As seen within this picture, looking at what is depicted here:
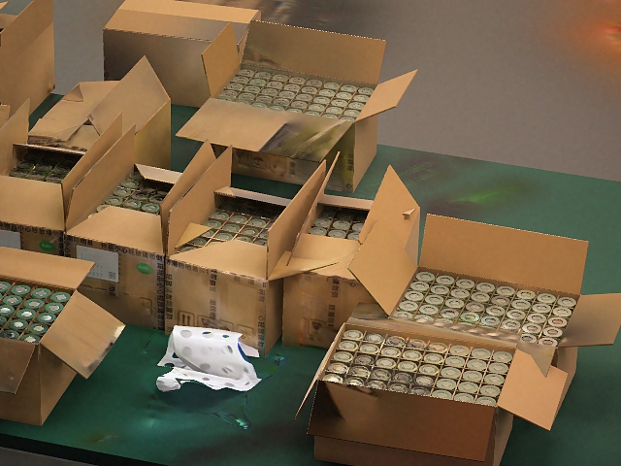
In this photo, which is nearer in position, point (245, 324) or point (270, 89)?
point (245, 324)

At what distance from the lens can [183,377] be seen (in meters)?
4.18

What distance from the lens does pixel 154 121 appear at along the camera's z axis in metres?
4.75

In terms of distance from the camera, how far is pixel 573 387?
4.20 m

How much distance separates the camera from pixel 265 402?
4136 millimetres

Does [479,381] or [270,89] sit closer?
[479,381]

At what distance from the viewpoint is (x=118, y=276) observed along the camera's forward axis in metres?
4.31

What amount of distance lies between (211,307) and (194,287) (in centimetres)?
4.5

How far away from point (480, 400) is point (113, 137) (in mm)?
992

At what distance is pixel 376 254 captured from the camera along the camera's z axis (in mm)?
4165

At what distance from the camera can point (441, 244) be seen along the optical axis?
13.897 feet

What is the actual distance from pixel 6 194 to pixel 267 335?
545 millimetres

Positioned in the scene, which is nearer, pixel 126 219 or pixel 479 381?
pixel 479 381

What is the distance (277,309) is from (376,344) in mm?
305

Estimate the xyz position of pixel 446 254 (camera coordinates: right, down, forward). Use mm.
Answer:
(236, 38, 4234)

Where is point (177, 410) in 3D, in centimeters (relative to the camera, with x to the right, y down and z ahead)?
(-22.4, 29.8, 410.8)

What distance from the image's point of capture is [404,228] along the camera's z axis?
433.9 cm
